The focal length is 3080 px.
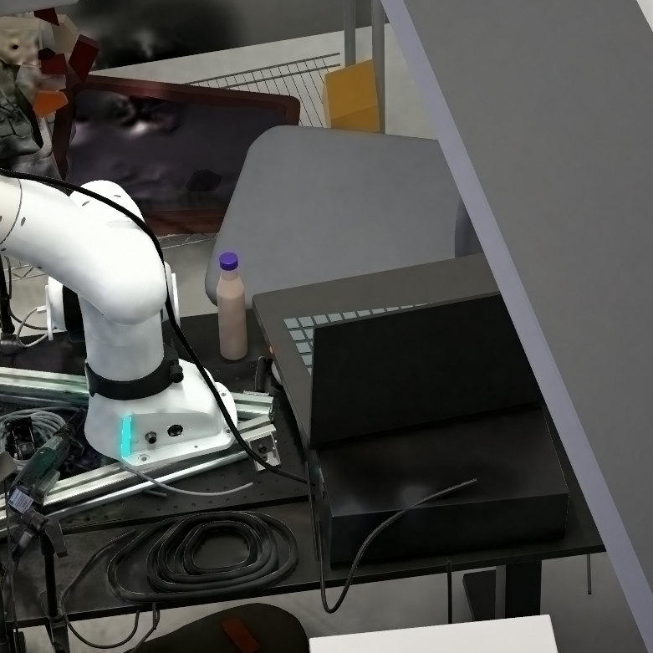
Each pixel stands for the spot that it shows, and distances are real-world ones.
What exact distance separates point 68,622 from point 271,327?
0.563 meters

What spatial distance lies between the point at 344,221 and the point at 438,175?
0.203 m

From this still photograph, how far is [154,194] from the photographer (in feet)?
19.145

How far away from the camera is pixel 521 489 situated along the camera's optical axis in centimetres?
434.0

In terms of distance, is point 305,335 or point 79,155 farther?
point 79,155

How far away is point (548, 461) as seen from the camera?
4.385m

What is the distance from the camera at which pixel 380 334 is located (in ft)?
13.960

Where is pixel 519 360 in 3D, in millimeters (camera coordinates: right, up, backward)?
(275, -49, -4379)

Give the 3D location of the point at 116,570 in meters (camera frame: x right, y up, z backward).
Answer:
(-0.298, -0.347, -4.374)

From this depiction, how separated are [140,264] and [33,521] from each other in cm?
37.9

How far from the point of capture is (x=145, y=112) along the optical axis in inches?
237.00

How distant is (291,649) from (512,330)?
101.0cm

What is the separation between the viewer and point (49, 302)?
15.062ft

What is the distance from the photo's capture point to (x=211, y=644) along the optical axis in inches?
201.80

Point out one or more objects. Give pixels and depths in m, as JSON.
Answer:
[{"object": "drinking bottle", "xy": [232, 299], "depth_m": 4.618}, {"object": "laptop", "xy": [416, 339], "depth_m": 4.285}]

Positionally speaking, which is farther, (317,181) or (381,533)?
(317,181)

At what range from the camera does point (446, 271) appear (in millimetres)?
4665

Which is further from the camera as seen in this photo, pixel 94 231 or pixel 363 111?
pixel 363 111
